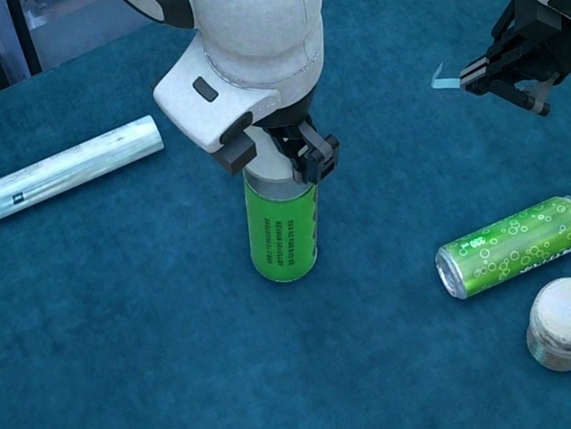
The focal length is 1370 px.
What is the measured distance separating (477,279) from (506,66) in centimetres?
26.1

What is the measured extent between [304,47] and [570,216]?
1.563ft

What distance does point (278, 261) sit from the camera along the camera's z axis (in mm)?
1328

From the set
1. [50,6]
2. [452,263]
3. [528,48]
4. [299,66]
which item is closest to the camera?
[299,66]

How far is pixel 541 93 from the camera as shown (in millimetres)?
1116

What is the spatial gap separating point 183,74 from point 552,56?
30.8 cm

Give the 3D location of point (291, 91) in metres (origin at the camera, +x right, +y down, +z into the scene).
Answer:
(0.005, -0.090, 1.002)

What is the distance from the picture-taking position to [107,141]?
140.3 centimetres

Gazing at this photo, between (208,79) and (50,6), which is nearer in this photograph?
(208,79)

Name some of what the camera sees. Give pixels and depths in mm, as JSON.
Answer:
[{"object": "long roll", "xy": [100, 154], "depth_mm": 1399}, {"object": "green drink can", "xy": [547, 239], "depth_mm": 1338}]

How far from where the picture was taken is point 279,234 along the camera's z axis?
1.264 meters

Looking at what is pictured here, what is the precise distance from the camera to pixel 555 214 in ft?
4.408

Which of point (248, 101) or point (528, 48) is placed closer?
point (248, 101)

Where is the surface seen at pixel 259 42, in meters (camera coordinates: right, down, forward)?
(-0.017, -0.116, 0.921)

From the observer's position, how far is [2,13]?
1.894m

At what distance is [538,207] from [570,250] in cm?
5.4

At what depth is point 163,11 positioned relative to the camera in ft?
3.079

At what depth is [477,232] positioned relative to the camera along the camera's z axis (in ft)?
4.430
